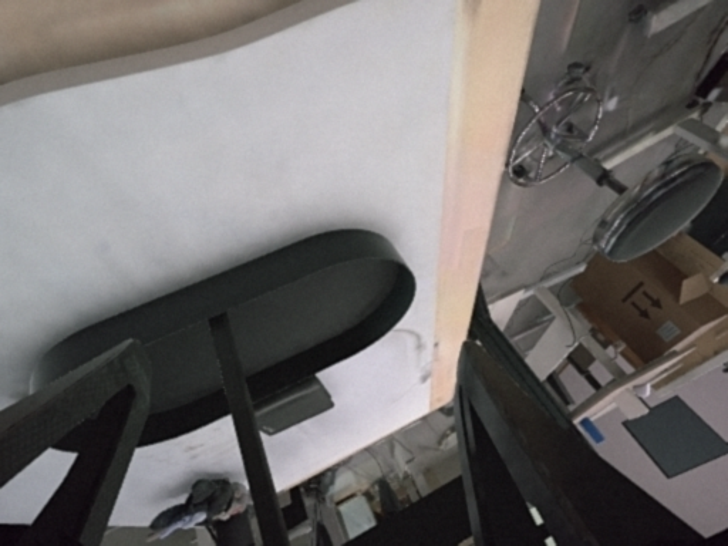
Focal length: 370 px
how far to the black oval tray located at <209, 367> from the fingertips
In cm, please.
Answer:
25.2 cm
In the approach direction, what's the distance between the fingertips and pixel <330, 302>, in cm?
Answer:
17.8 cm
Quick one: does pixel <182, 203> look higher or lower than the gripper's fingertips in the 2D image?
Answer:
higher
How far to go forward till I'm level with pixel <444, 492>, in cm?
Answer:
1.0 cm
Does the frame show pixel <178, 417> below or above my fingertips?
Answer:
below
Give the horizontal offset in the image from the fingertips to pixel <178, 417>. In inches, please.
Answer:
6.1 in left
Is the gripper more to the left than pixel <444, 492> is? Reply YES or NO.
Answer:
YES
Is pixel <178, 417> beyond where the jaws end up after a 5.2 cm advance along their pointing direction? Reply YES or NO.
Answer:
YES
